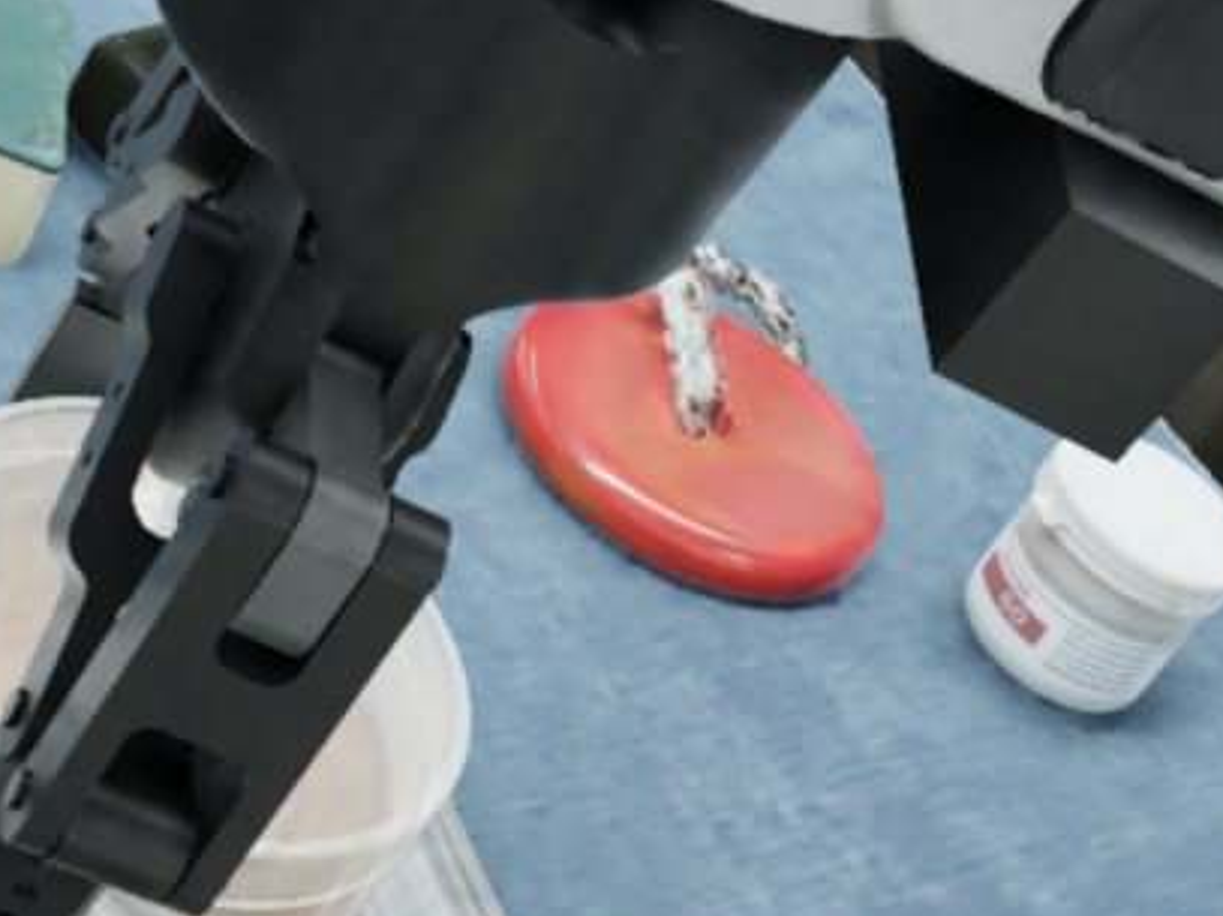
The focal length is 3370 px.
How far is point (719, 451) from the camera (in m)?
0.77
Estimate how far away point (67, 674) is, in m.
0.39
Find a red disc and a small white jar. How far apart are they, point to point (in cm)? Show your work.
Red disc: pixel (788, 482), depth ≈ 77.5 cm
Small white jar: pixel (1080, 614), depth ≈ 76.6 cm
Gap across the image ≈ 7.2 cm
Depth gap = 77.5 - 76.6 = 0.9 cm
Straight-line distance = sqrt(gap across the image^2 + depth gap^2) = sqrt(7.2^2 + 0.9^2) = 7.3 cm
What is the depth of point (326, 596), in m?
0.36
